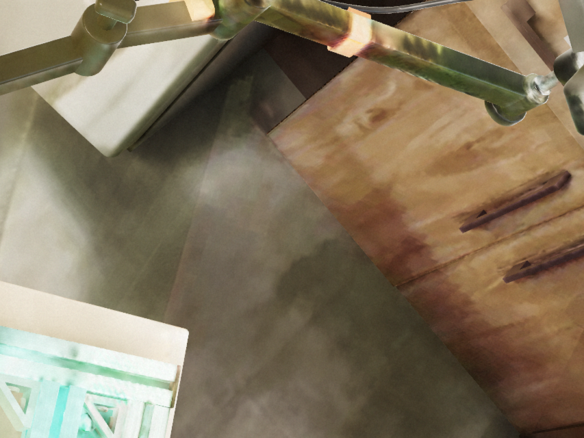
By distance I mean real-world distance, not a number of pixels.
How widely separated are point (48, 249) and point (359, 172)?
526mm

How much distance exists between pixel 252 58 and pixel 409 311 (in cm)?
57.1

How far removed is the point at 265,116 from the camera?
191.3cm

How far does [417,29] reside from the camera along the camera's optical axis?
4.538ft

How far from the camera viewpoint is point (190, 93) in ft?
5.26

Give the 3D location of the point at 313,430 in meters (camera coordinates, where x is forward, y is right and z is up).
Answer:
(1.769, 0.037, -0.372)

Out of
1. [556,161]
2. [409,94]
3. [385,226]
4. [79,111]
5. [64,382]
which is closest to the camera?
[64,382]

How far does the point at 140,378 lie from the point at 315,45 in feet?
4.11

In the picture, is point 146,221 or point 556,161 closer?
point 556,161

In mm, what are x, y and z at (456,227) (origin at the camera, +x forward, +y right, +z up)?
(1585, 260, -13)

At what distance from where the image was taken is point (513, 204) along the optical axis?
142.0 cm

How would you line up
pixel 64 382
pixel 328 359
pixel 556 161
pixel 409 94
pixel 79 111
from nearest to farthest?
pixel 64 382, pixel 556 161, pixel 409 94, pixel 79 111, pixel 328 359

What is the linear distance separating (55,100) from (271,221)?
1.507 feet

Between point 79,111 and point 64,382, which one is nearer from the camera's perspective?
point 64,382

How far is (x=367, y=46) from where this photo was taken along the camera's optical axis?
68.9cm

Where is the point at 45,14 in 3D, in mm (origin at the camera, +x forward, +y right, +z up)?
(1455, -357, 296)

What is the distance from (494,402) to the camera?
5.982 feet

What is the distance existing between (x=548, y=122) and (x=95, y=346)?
717 millimetres

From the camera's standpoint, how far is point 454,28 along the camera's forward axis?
133.9 cm

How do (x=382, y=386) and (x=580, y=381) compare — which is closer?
(x=580, y=381)

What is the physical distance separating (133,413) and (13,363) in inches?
4.30

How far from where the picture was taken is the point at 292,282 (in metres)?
1.83

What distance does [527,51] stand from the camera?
1.28 meters
